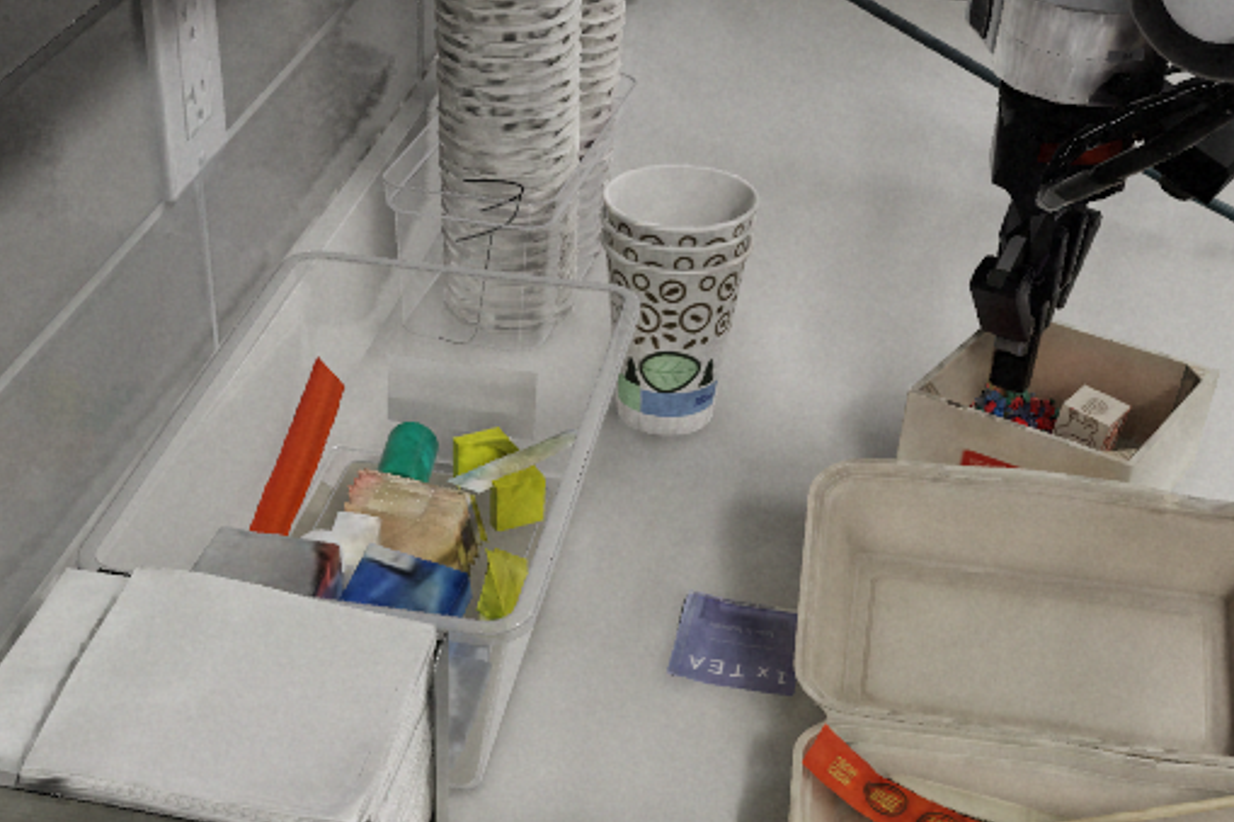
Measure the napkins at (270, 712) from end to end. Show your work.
Real span ≈ 12.5 cm
Edge pixels: (73, 673), (394, 737)
Apparent span = √((394 - 73)² + (737 - 673)²) = 327 px
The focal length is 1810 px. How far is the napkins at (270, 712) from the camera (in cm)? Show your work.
Depth = focal length × real span / apparent span = 1810 × 12.5 / 327 = 69.2 cm
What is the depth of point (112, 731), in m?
0.665
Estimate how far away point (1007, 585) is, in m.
0.926
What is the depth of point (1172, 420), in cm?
98.9
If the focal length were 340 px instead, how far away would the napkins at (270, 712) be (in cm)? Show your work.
Depth = focal length × real span / apparent span = 340 × 12.5 / 327 = 13.0 cm
